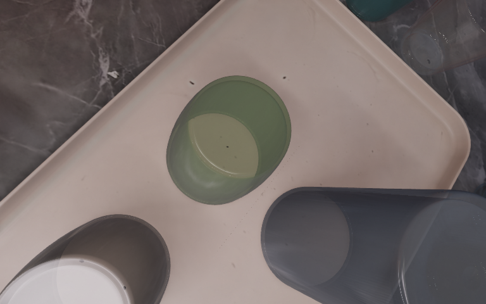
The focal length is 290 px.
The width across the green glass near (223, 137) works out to 2.1in.
